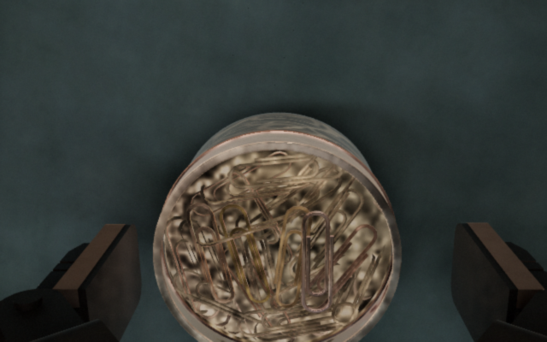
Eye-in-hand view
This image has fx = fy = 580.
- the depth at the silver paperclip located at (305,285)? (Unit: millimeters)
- roughly 147 millimeters
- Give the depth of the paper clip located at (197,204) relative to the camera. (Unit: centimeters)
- roughly 14.3 centimeters
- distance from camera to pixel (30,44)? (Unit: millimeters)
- roughly 161 millimeters
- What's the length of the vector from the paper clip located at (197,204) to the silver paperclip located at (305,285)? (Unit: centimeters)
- roughly 3.4 centimeters
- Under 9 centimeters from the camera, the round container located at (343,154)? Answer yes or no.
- no
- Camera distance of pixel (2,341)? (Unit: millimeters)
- roughly 98 millimeters
